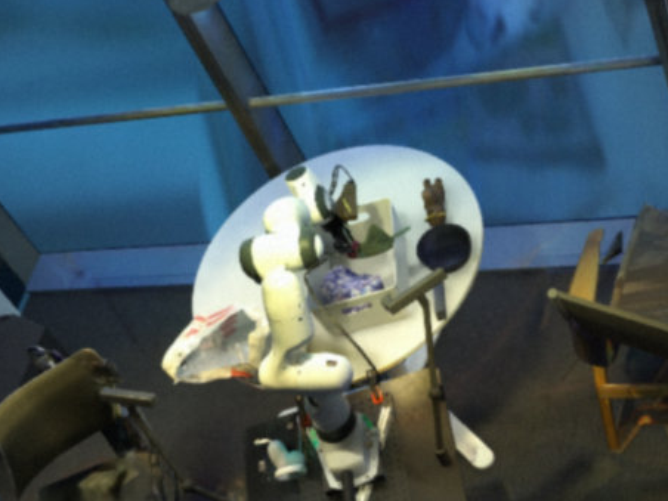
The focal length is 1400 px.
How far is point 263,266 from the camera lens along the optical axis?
3559mm

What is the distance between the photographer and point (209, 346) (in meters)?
4.451

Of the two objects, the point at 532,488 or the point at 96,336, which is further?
the point at 96,336

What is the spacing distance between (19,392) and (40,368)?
0.371ft

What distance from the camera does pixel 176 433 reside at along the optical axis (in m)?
5.349

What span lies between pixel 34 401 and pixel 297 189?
1011 mm

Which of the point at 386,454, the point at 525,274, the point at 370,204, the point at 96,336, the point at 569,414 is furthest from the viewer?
the point at 96,336

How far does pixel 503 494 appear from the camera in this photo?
15.234ft

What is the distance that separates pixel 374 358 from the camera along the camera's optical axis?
4235 mm

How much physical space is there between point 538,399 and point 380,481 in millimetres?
1188

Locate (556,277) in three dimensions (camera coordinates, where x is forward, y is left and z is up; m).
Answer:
(5.150, -0.815, -0.097)

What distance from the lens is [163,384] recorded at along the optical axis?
18.175 ft

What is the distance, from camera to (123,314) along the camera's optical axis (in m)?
5.889

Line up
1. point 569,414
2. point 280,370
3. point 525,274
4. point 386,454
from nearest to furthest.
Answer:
point 280,370
point 386,454
point 569,414
point 525,274

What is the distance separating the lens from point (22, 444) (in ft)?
13.633

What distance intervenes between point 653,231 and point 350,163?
3.431 feet

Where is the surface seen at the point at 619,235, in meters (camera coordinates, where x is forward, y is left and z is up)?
(4.708, -0.958, 0.050)

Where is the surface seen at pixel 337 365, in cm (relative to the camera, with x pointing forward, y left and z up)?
(358.6, -0.9, -29.4)

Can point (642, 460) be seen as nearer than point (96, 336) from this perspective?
Yes

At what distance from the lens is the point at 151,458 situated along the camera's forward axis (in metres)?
4.404

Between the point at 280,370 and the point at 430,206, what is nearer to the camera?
the point at 280,370

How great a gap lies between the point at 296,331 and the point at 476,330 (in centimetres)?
169.7

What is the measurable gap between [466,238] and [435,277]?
2.573 feet
